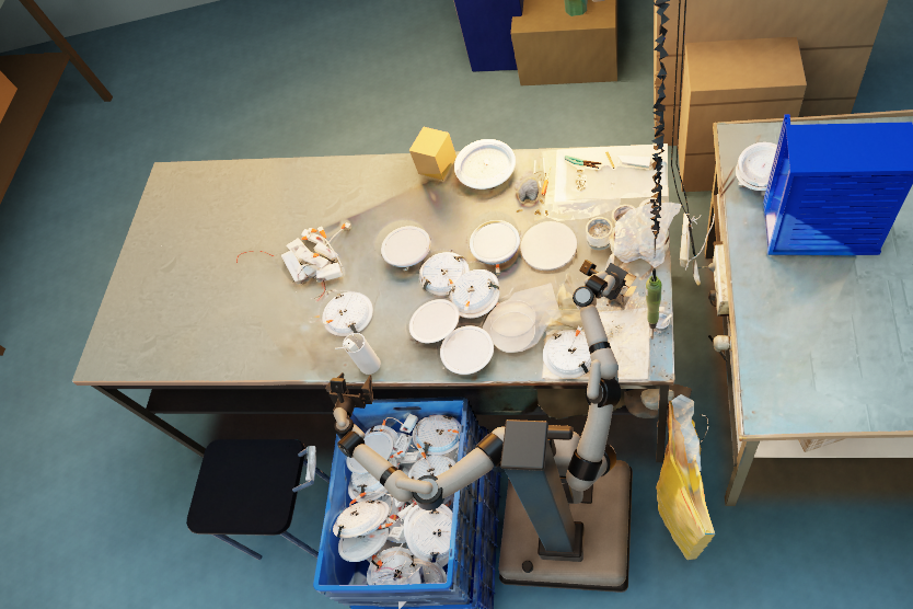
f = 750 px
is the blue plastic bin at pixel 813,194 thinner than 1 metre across Yes
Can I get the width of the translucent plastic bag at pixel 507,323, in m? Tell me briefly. About 0.25 metres.
